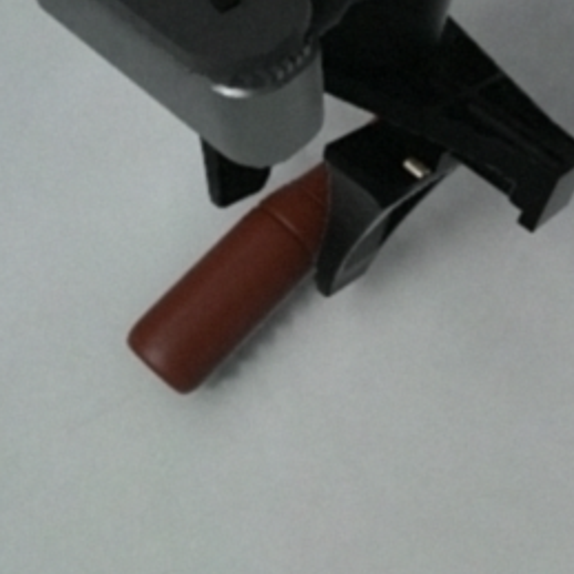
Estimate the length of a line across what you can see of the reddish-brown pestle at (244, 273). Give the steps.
Actual span ≈ 3.1 cm
Opposite edges: (214, 243), (279, 308)
Apparent span = √((279 − 214)² + (308 − 243)²) = 92 px
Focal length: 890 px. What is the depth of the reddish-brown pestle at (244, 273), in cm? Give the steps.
Distance = focal length × actual span / apparent span = 890 × 3.1 / 92 = 30.0 cm
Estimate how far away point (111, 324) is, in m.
0.332
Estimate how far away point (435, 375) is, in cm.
29.9
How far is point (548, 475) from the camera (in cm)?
27.7
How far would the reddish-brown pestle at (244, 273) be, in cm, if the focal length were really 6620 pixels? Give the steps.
Distance = focal length × actual span / apparent span = 6620 × 3.1 / 92 = 223.1 cm
